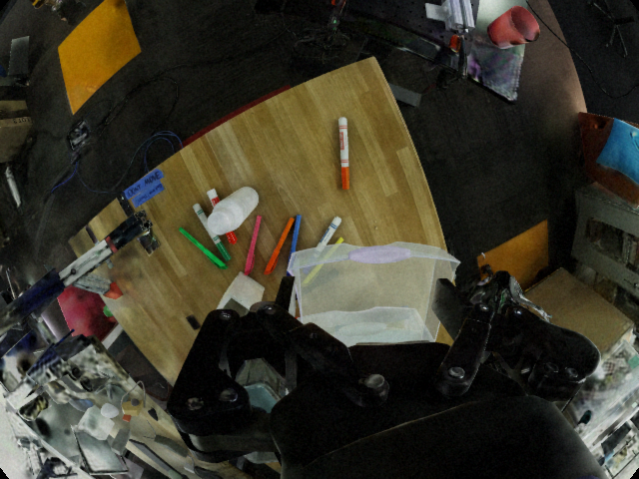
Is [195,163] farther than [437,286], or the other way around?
[195,163]

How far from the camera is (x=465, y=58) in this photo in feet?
1.24

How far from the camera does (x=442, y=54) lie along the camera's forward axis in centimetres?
41.2

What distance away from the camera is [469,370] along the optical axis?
0.219 feet

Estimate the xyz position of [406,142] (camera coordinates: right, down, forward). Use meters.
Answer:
(0.172, -0.192, 0.491)

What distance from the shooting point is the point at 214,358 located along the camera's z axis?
0.08 meters

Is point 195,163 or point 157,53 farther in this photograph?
point 157,53

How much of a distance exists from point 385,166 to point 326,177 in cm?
11.8

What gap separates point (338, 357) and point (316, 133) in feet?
1.54

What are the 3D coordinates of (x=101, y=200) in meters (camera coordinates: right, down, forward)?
(-1.300, -0.235, 1.234)

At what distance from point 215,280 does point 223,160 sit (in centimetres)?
26.9

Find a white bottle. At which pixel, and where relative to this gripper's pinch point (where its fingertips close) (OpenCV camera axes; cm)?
(245,202), offset (-14.8, -8.8, 25.4)

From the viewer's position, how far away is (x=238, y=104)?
112.2 cm

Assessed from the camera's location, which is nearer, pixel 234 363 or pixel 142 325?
pixel 234 363

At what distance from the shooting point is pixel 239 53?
1035 mm

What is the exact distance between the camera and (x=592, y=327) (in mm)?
986

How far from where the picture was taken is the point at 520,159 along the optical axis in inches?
48.28

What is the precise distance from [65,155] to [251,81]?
4.311 feet

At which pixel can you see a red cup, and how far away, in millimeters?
(515, 33), 313 millimeters
